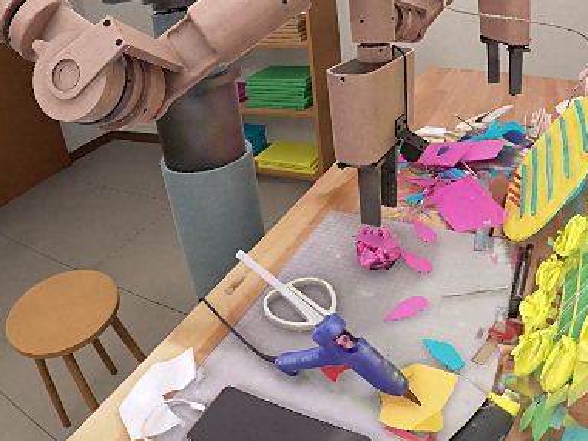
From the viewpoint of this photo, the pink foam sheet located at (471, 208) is 69 cm away.
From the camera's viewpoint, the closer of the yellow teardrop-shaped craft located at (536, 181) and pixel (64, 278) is the yellow teardrop-shaped craft located at (536, 181).
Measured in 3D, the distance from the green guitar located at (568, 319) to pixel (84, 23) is 53 cm.
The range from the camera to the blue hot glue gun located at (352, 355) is 39 cm.
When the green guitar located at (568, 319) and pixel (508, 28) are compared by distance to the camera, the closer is the green guitar located at (568, 319).
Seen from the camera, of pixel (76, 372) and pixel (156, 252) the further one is pixel (156, 252).
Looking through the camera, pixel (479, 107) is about 110 cm away.
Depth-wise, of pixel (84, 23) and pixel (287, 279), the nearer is pixel (84, 23).
